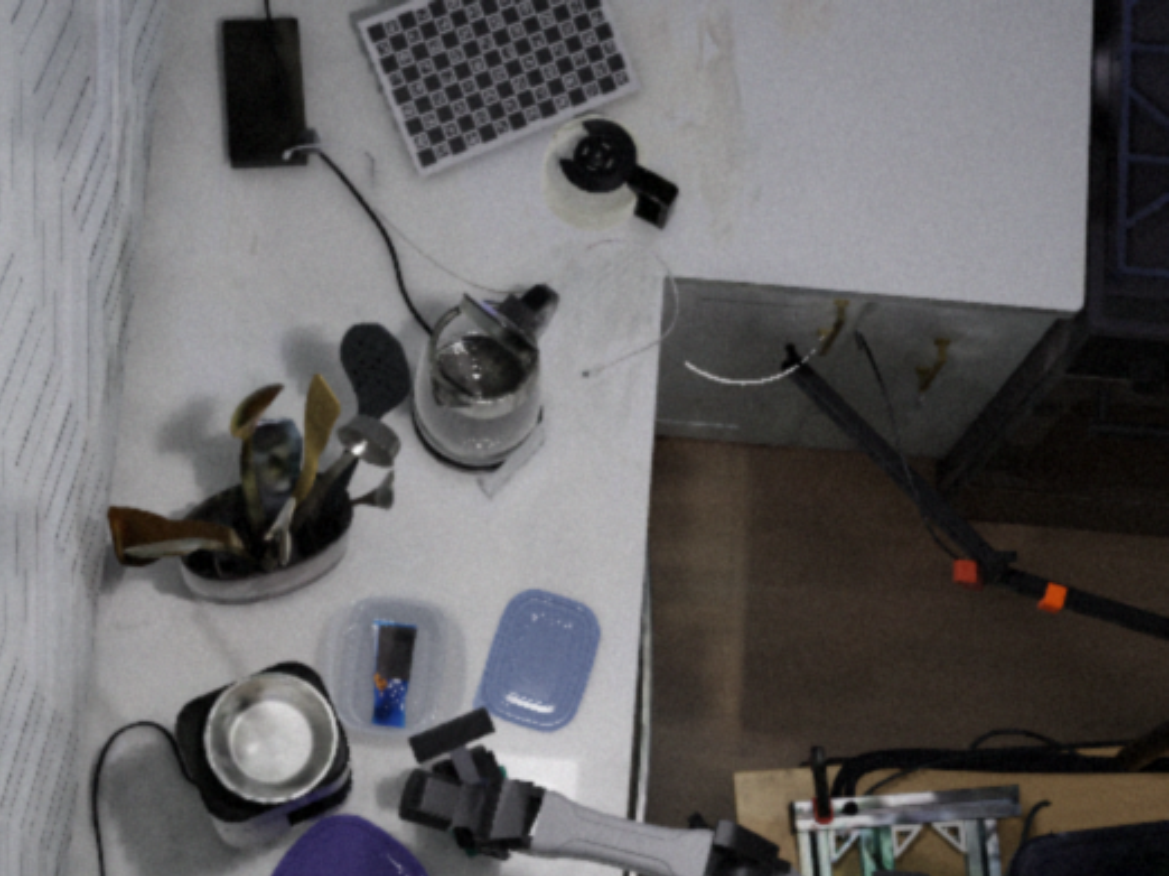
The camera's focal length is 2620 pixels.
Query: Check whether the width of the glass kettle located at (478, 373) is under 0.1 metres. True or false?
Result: False
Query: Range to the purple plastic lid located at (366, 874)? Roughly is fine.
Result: 3.0 metres
